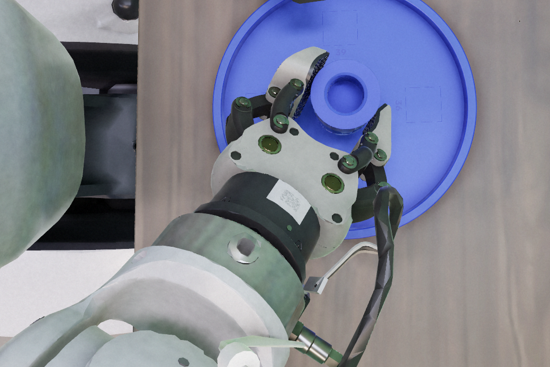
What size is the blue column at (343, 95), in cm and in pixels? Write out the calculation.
True span ~ 4.4 cm
Opposite edges: (319, 120), (370, 69)
Span in pixels = sqrt((370 - 319)**2 + (120 - 69)**2) = 72 px
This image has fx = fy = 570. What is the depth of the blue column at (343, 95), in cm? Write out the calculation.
Depth = focal length * true span / span in pixels = 570 * 4.4 / 72 = 34.8 cm
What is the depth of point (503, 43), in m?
0.443
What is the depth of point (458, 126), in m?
0.436
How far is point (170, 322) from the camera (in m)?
0.247
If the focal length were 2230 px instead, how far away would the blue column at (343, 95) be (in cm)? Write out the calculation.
Depth = focal length * true span / span in pixels = 2230 * 4.4 / 72 = 136.3 cm
